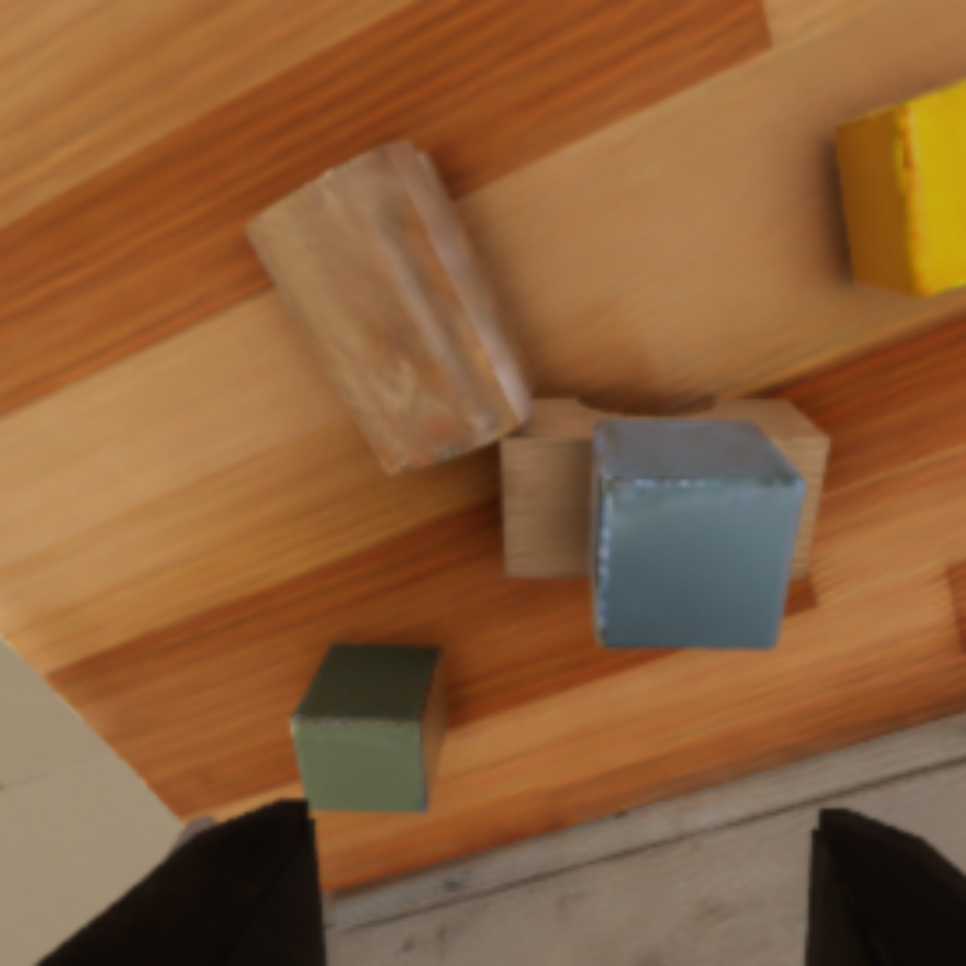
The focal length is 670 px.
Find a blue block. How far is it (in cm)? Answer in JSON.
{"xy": [694, 540], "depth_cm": 9.8}
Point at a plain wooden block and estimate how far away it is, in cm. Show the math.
Location: (411, 386)
Edge pixels: (315, 353), (482, 269)
Span in the image = sqrt((482 - 315)^2 + (353 - 269)^2) = 187 px
True span ≈ 3.6 cm
Distance = focal length * true span / span in the image = 670 * 3.6 / 187 = 12.9 cm
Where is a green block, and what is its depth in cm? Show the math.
Location: (383, 747)
Edge pixels: (369, 644), (369, 811)
Span in the image = 811 - 644 = 167 px
True span ≈ 4.0 cm
Distance = focal length * true span / span in the image = 670 * 4.0 / 167 = 16.0 cm
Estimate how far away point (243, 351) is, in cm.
14.5
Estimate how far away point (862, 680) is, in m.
0.182
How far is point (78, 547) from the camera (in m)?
0.166
